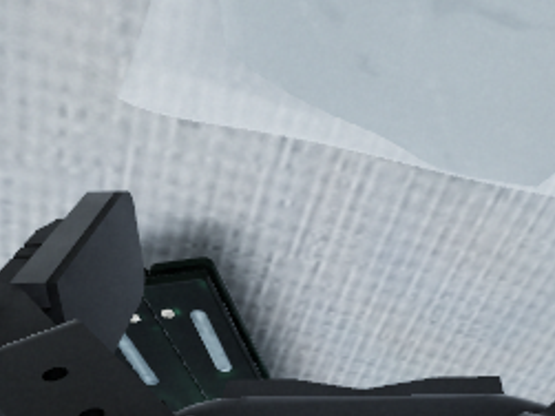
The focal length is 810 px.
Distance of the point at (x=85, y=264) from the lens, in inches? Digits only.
5.0

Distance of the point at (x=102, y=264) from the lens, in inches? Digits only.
5.3

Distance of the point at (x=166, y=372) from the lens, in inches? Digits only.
15.2

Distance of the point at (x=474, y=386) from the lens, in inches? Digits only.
3.4

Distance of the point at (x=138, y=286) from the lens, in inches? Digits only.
6.0

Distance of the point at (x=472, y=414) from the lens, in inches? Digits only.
3.2

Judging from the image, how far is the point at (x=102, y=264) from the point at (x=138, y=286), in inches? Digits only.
0.8

